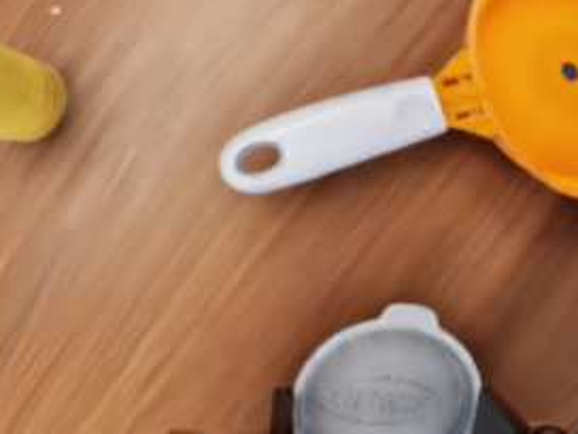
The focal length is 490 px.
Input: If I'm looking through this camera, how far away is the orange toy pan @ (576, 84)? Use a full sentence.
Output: The distance between the camera and the orange toy pan @ (576, 84) comes out to 15.3cm.
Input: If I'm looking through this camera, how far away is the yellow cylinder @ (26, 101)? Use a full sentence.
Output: The distance between the camera and the yellow cylinder @ (26, 101) comes out to 13.4cm.
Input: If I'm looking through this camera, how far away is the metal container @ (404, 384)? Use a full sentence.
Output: The distance between the camera and the metal container @ (404, 384) comes out to 15.5cm.
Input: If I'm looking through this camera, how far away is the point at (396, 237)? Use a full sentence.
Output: The distance between the camera and the point at (396, 237) comes out to 16.4cm.
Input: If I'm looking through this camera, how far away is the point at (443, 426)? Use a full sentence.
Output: The distance between the camera and the point at (443, 426) comes out to 15.6cm.
